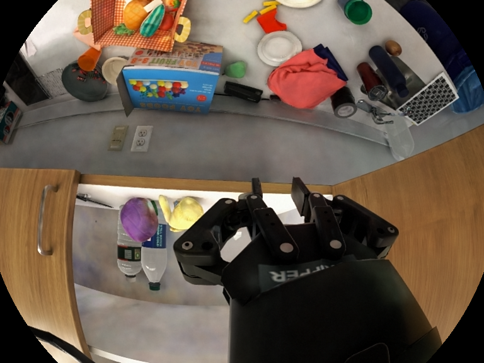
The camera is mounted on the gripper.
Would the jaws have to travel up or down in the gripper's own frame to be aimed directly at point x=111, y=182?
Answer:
Down.
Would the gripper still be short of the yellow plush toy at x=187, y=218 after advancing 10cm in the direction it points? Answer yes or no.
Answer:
No.
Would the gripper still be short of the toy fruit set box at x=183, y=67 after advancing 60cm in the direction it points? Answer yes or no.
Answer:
No.
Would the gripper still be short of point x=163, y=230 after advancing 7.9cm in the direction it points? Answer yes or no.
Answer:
Yes.
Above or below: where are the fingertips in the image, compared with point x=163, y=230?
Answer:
Above.
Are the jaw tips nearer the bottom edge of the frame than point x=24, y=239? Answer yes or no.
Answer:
No.
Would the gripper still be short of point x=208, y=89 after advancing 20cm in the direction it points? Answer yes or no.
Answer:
Yes.
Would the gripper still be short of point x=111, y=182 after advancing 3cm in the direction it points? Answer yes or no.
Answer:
Yes.
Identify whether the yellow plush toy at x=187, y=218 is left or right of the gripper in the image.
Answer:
Left.
